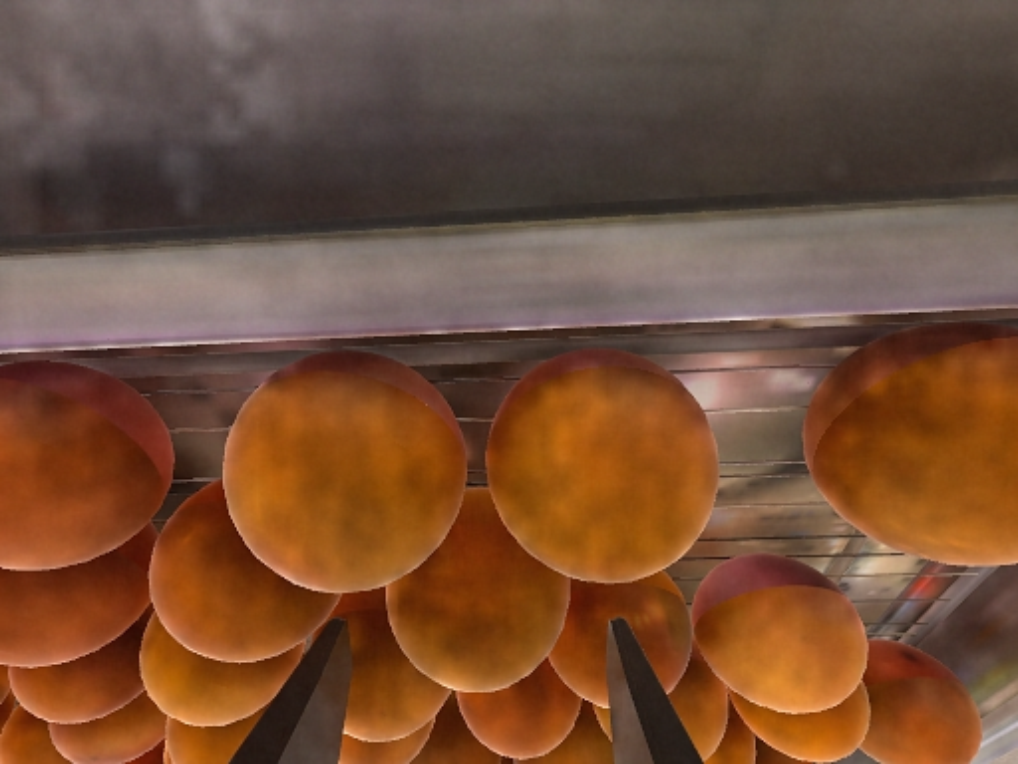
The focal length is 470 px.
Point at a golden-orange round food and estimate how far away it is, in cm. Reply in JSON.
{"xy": [808, 633], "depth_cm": 10.2}
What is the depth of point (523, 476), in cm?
6.8
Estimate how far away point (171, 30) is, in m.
0.07
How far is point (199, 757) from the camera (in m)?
0.12
